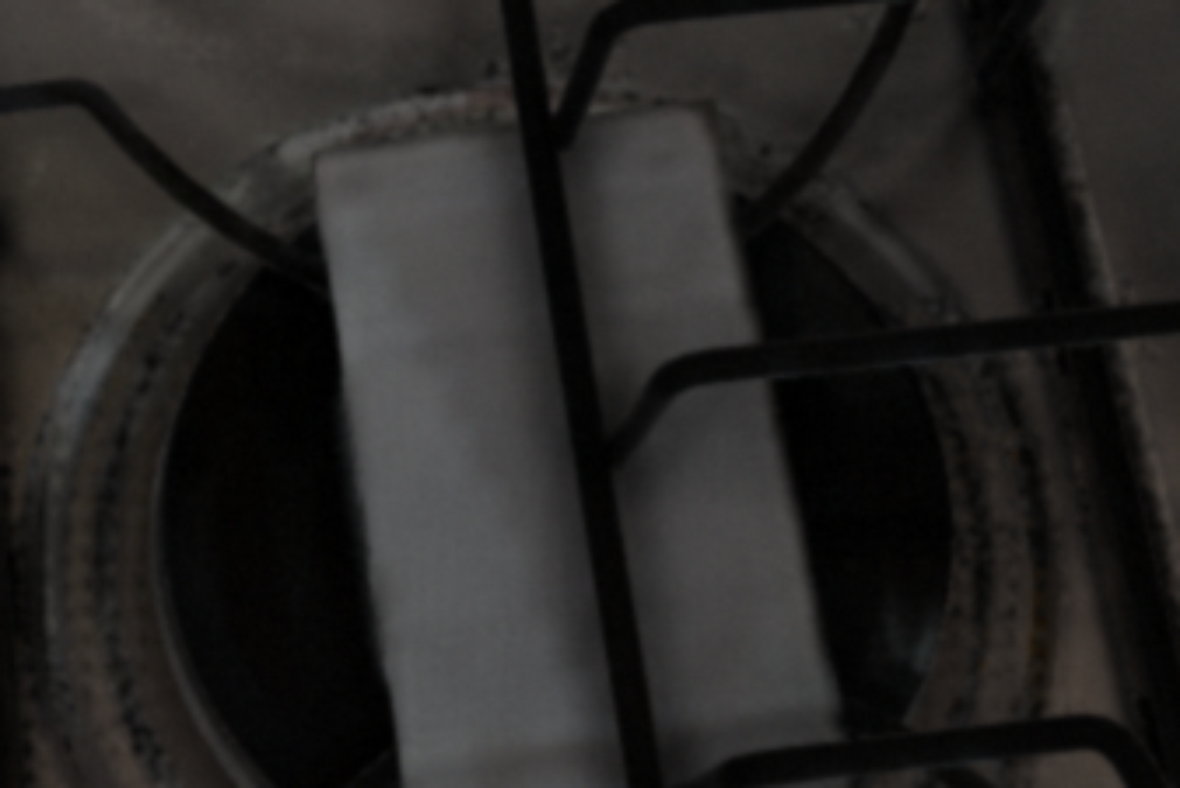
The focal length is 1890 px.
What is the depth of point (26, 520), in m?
0.324
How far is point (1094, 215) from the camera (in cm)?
32.9
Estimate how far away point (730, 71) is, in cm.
34.3
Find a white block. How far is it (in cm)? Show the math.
Position in the image: (516, 555)
Edge pixels: (361, 515), (577, 484)
Size in the image = √((577 - 361)² + (515 - 484)²) = 218 px
Real size ≈ 3.2 cm
Depth = focal length · real size / size in the image = 1890 · 3.2 / 218 = 27.7 cm
